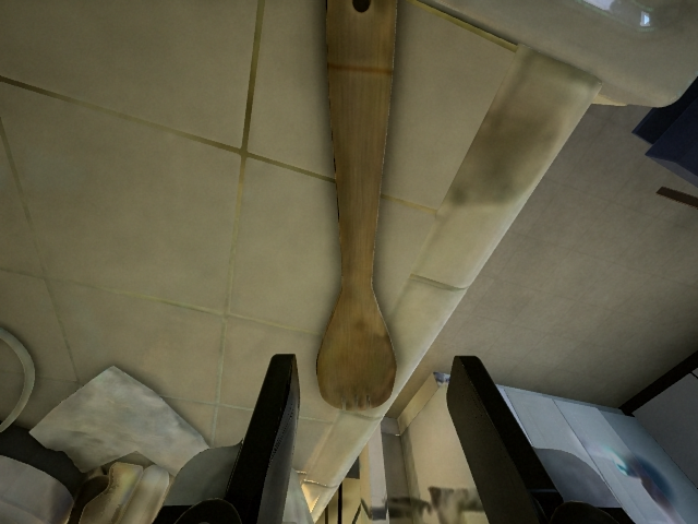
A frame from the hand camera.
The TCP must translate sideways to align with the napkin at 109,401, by 0.20 meters to the left.
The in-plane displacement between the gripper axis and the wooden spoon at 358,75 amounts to 0.00 meters to the left and 0.09 meters up.
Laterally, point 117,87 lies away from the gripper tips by 0.11 meters to the left.
